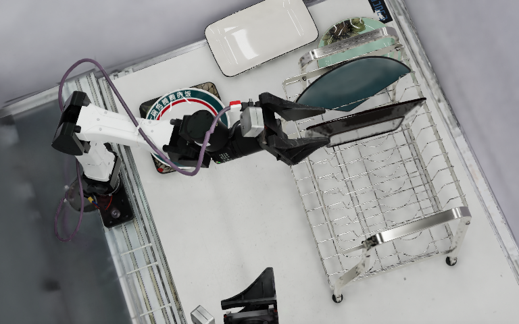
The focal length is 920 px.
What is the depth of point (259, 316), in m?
1.685
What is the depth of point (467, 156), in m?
2.134
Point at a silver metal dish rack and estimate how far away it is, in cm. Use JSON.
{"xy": [342, 283], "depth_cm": 187.7}
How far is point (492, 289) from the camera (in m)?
2.007
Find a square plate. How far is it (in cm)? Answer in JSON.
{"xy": [213, 90], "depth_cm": 219.9}
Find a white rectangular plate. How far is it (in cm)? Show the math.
Position in the image: (269, 32)
Edge pixels: (212, 54), (309, 12)
Apparent span = √((309 − 212)² + (54 − 12)²) = 106 px
Actual span ≈ 25.8 cm
Depth = focal length × actual span / apparent span = 920 × 25.8 / 106 = 223.9 cm
